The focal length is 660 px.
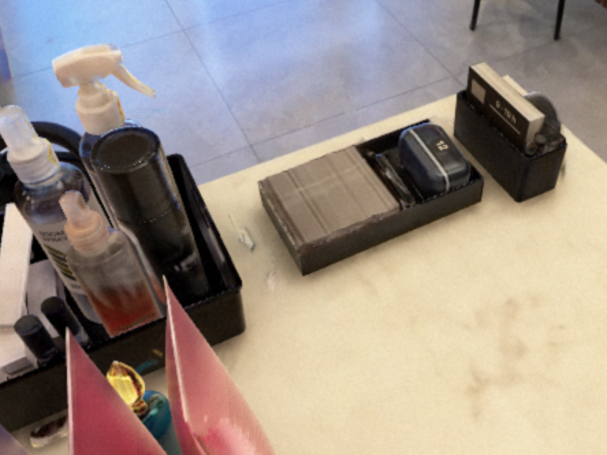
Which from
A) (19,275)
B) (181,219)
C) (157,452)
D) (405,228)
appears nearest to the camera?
(157,452)

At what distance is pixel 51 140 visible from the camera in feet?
3.178

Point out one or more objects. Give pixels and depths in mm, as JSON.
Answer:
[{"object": "black case", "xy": [432, 176], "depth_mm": 549}, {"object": "white slim box", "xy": [17, 256], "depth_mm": 519}, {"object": "spray bottle", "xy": [111, 268], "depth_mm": 425}]

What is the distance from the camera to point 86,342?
495mm

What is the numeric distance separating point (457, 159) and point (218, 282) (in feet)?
0.737

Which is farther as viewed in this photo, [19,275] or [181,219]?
[19,275]

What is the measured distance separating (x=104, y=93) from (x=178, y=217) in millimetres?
92

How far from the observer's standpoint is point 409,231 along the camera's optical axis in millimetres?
563

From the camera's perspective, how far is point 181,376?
0.901ft

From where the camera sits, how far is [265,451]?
361mm

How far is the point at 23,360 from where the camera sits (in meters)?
0.492

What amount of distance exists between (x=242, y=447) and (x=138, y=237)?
0.174 metres

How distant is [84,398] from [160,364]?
0.718 feet

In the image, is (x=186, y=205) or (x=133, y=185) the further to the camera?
(x=186, y=205)

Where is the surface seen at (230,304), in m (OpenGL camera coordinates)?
(-0.051, -0.054, -0.479)

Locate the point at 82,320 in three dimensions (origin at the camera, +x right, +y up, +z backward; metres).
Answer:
(-0.172, -0.072, -0.536)

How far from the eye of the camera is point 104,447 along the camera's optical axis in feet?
0.909

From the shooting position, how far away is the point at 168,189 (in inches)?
16.99
